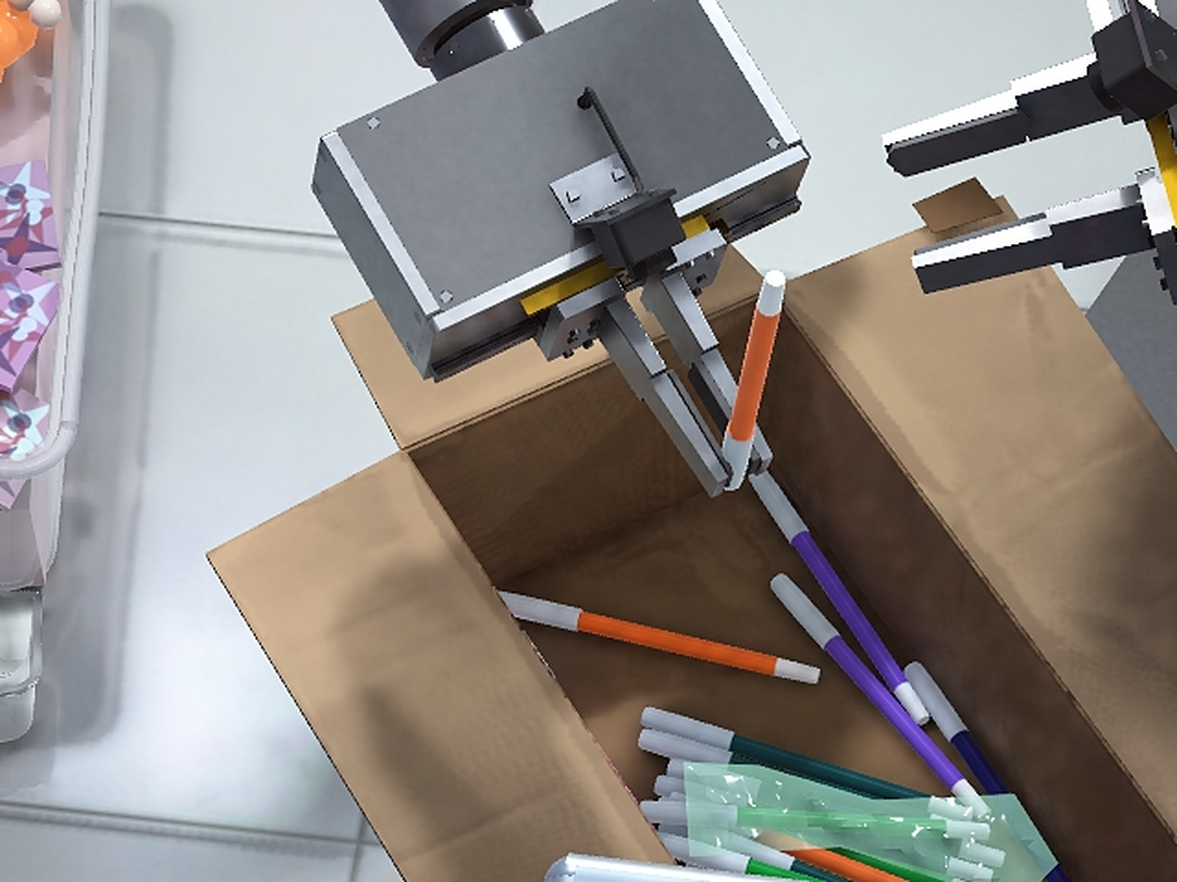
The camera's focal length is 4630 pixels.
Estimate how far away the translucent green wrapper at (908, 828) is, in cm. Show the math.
Physical size: about 15.0 cm
Opposite edges: (686, 806), (1044, 842)
Size in pixels = sqrt((1044 - 686)^2 + (842 - 806)^2) = 360 px
Depth = focal length * physical size / size in pixels = 4630 * 15.0 / 360 = 192.9 cm
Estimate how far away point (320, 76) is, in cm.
281.4
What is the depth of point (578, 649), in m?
1.991
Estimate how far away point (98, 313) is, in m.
2.712
